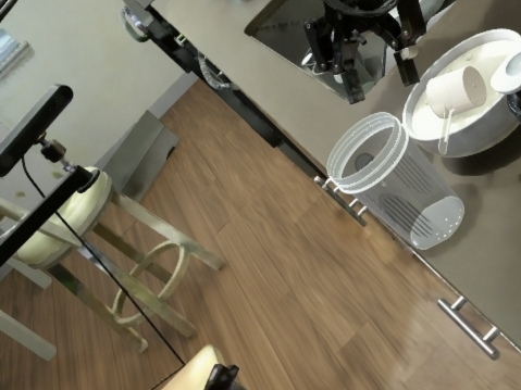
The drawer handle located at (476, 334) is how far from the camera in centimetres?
91.9 centimeters

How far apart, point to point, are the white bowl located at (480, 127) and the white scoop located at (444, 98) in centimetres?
5.0 centimeters

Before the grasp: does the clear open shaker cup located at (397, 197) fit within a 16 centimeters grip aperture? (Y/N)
Y

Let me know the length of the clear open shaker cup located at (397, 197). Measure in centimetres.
15.2 centimeters

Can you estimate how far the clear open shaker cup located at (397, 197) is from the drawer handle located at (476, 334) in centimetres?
20.5 centimeters

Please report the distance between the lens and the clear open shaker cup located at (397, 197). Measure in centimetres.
82.8 centimeters

